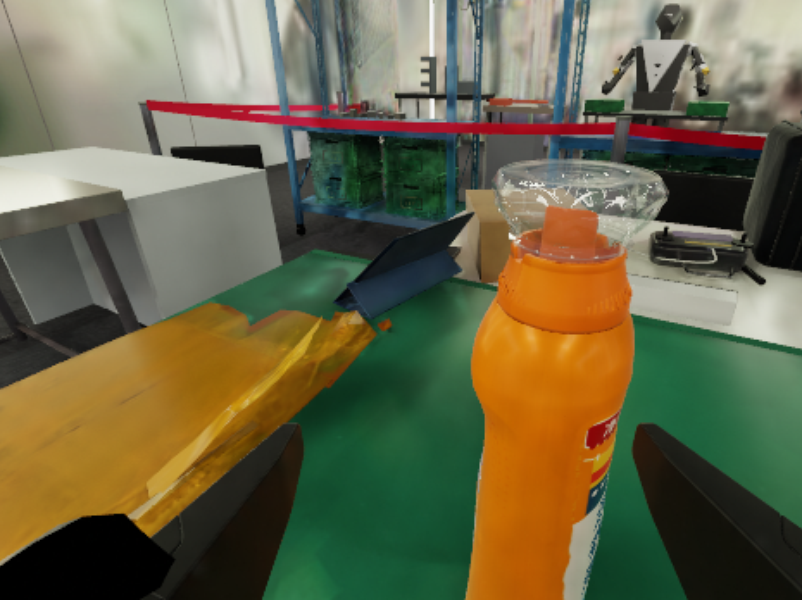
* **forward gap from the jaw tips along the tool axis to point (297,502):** 7 in
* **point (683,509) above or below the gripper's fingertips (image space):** below
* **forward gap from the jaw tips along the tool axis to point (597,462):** 2 in
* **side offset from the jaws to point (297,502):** 5 in to the left
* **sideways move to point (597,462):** 2 in to the right
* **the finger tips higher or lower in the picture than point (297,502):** higher
